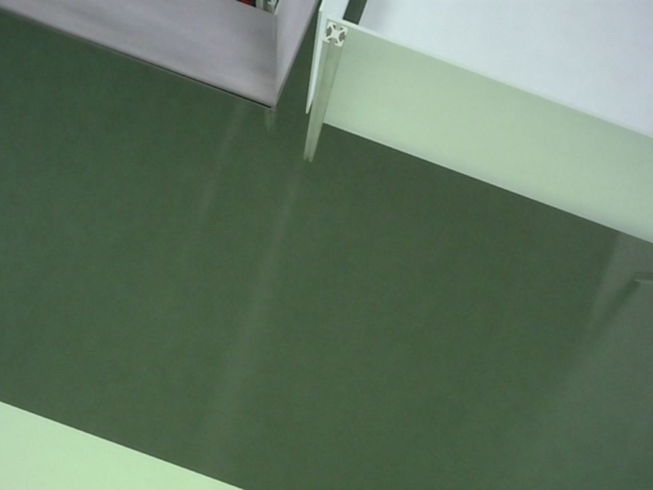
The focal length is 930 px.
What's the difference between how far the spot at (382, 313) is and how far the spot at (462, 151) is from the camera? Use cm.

99cm

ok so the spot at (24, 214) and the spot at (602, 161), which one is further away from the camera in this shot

the spot at (24, 214)

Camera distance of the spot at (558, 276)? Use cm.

310cm

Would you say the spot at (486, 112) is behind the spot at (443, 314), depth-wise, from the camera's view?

no

